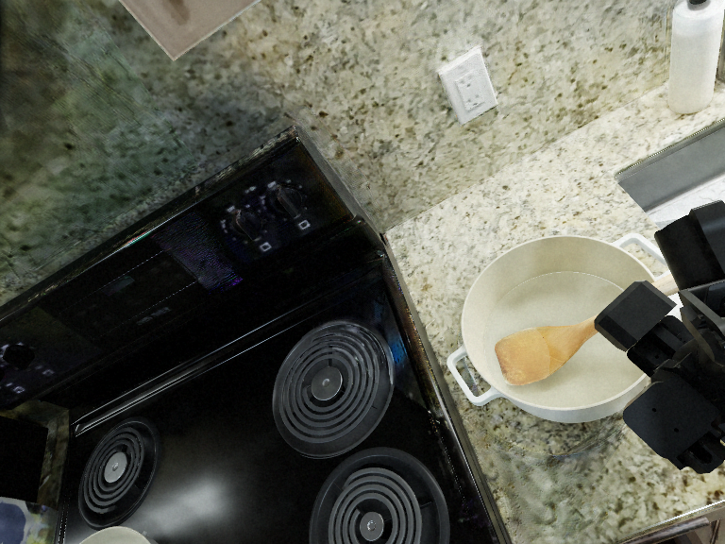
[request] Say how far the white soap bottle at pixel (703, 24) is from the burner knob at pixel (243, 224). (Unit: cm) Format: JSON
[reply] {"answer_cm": 70.9}
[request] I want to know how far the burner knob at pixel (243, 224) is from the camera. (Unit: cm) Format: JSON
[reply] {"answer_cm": 70.2}
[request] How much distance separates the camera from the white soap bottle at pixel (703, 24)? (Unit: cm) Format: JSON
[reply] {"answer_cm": 67.3}
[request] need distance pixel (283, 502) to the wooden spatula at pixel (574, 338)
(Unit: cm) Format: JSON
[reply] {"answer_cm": 48.0}
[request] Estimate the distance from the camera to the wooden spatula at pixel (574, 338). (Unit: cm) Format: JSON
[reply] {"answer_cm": 64.8}
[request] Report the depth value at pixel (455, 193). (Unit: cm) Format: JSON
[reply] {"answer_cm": 93.3}
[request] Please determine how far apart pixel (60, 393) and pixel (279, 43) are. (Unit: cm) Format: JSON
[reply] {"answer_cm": 80.7}
